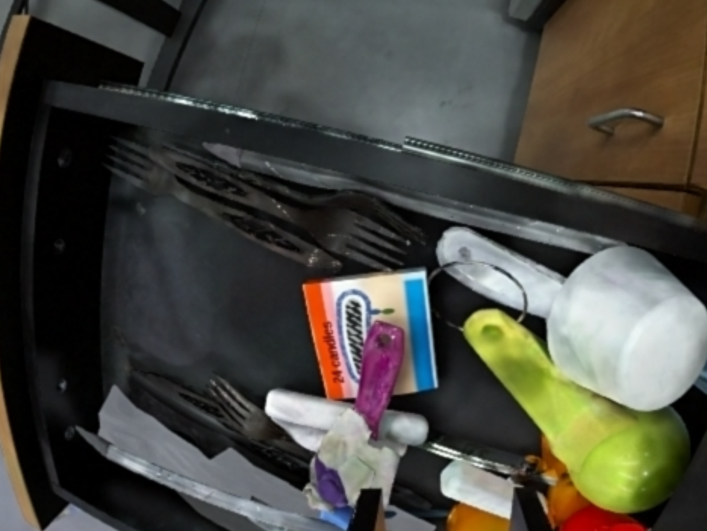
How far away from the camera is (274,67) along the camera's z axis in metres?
0.913

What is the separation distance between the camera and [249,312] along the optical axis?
0.256 m

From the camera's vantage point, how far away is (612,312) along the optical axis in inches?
6.73

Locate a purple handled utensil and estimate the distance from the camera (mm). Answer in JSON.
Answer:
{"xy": [339, 454], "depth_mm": 227}

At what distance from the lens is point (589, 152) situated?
41.3 cm

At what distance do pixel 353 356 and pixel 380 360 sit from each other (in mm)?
24

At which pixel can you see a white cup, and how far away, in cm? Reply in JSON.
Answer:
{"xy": [645, 315], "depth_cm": 15.5}

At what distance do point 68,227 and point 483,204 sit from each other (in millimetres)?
236

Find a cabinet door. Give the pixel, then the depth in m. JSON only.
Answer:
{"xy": [609, 61], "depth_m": 0.380}

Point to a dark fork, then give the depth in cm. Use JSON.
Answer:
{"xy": [306, 253], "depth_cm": 23.7}

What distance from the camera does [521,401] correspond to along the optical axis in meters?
0.223

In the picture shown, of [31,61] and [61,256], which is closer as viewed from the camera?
[31,61]

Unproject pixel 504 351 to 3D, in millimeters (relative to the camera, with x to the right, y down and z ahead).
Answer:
(80, 48, 219)

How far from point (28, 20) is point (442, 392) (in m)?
0.312

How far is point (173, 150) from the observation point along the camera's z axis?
0.235m

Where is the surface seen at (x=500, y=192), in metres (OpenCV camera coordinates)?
(0.057, -0.028, 0.157)

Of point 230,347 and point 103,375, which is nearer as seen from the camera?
point 230,347

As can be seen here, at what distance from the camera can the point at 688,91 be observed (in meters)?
0.226

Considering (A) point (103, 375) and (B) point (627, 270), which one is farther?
(A) point (103, 375)

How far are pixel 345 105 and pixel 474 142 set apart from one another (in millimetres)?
301

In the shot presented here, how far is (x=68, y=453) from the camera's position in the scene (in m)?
0.249
